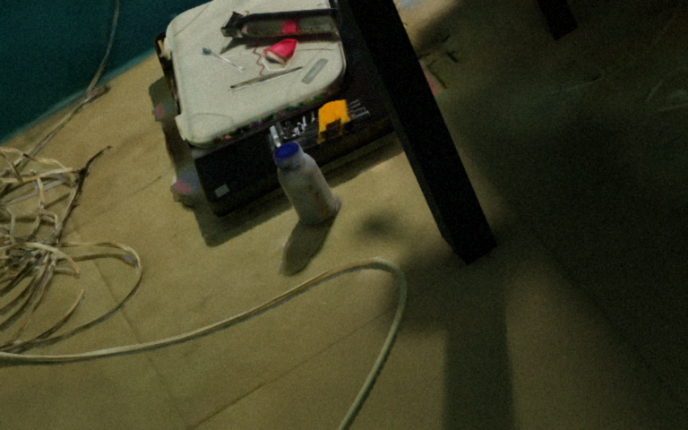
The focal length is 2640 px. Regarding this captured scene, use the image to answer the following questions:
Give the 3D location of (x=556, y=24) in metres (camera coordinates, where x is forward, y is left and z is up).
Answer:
(3.003, -0.242, 0.217)

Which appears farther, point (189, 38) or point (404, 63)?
point (189, 38)

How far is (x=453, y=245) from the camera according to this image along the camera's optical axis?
275.9cm

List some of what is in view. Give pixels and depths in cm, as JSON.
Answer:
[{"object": "small pink wedge", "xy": [283, 49], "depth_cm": 307.7}, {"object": "small white bottle", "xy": [302, 188], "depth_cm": 290.5}]

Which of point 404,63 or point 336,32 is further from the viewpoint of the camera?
point 336,32

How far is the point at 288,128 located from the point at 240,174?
0.077 meters

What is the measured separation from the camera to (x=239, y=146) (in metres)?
3.035

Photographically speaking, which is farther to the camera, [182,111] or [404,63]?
[182,111]

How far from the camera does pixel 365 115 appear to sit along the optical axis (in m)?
2.976

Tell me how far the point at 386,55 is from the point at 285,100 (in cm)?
43.7

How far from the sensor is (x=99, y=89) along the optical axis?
3326mm

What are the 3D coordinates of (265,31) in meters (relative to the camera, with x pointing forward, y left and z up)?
(3.101, 0.092, 0.215)

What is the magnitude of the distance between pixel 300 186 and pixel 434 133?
0.888ft

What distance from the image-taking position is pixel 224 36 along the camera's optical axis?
3.130 meters

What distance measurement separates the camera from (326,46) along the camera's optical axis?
3.074 metres

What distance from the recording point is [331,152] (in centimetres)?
297.6

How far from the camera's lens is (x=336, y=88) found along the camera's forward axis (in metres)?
3.030

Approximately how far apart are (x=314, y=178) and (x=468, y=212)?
234 mm
